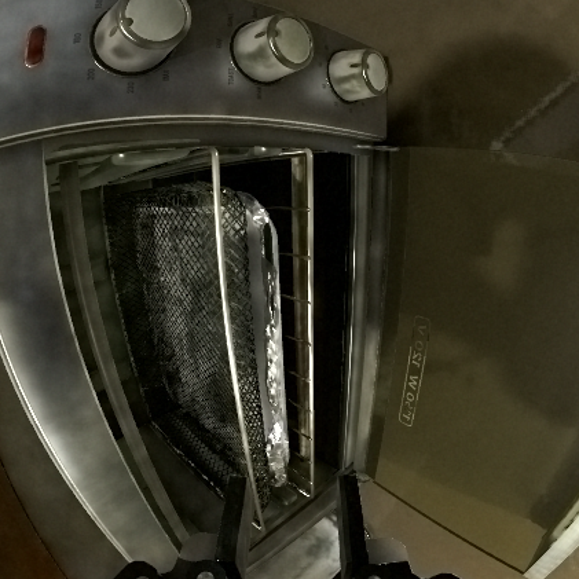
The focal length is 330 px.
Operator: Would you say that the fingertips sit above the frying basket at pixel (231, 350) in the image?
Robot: No.
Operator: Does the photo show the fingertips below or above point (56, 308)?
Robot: Below.
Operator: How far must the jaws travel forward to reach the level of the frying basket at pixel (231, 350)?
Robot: 8.1 cm.
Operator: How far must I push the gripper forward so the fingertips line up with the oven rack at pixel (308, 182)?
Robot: 12.5 cm.
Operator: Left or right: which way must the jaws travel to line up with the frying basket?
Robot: Left.
